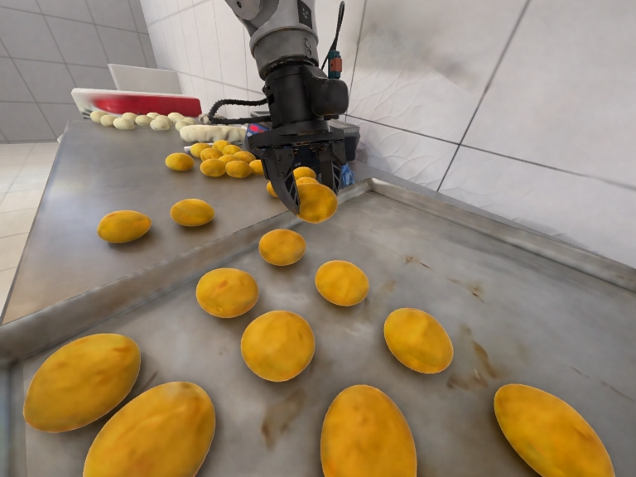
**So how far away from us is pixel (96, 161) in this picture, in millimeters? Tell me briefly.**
It's about 599 mm away.

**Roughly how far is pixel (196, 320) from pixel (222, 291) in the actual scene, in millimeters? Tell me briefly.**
That's roughly 50 mm.

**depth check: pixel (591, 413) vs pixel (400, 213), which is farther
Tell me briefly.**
It would be pixel (400, 213).

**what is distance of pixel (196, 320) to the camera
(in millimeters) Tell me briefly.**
Its depth is about 245 mm.

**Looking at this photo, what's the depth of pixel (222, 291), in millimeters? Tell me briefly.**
It's roughly 236 mm from the lens.

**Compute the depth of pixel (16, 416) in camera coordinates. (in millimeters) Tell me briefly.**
Estimated at 165 mm.

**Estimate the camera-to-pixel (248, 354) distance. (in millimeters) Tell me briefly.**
Maybe 192 mm.

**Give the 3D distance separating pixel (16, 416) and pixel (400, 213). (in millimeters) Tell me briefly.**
600 mm

